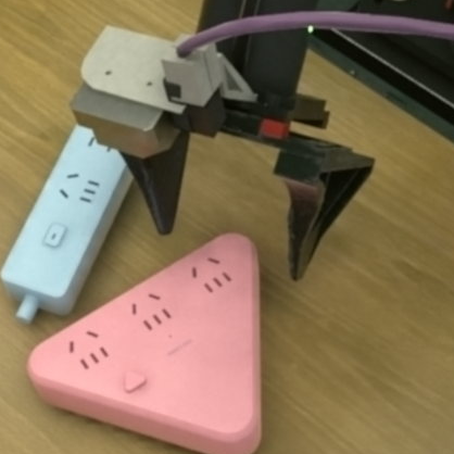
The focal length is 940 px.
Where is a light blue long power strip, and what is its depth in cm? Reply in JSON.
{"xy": [64, 244], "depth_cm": 56.3}
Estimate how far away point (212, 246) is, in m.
0.558
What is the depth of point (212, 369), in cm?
50.8
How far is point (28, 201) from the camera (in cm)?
61.1
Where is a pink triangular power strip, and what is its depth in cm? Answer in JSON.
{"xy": [103, 369], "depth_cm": 51.6}
